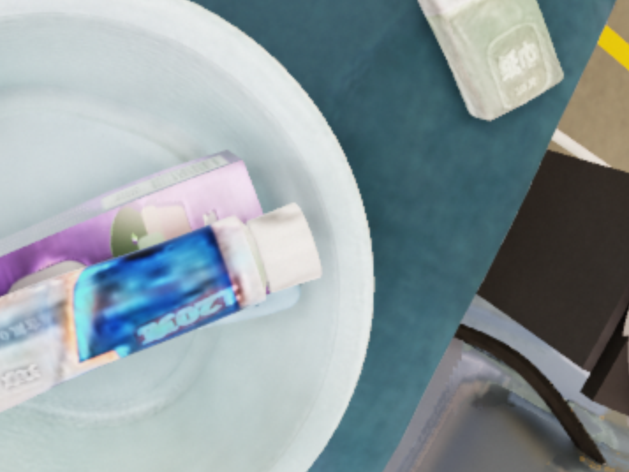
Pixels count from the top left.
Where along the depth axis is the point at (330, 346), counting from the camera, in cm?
About 28.0cm.
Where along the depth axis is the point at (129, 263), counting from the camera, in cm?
About 23.3cm.
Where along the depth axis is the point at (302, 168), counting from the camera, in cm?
About 25.8cm.
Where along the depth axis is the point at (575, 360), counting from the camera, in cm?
About 43.9cm.
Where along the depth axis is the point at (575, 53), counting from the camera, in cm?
About 36.6cm.
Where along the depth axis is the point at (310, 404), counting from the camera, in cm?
About 28.4cm.
